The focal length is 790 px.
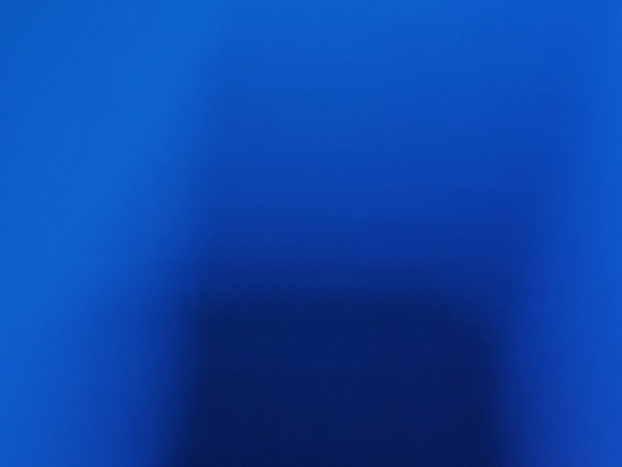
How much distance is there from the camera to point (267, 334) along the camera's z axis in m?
0.05

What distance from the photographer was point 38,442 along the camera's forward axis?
1.80 inches

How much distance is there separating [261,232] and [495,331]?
0.052 feet

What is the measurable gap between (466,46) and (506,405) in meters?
0.03

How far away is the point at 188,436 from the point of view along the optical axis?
4.5 centimetres

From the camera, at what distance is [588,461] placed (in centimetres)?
4.4

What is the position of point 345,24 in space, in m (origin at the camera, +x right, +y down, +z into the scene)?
(0.002, -0.015, 0.057)

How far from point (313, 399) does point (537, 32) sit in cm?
3.0

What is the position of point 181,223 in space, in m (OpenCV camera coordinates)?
(-0.008, -0.001, 0.051)

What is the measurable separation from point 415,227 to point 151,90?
21 millimetres

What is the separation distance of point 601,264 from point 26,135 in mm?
39

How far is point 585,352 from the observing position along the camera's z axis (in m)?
0.05

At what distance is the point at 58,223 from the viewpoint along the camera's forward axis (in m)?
0.05

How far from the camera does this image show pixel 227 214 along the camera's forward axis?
0.05 m

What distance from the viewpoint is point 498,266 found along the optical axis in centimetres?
4.9

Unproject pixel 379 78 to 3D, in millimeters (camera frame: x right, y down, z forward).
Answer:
(5, -11, 55)

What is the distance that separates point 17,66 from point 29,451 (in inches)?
1.06

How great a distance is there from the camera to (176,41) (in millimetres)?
57
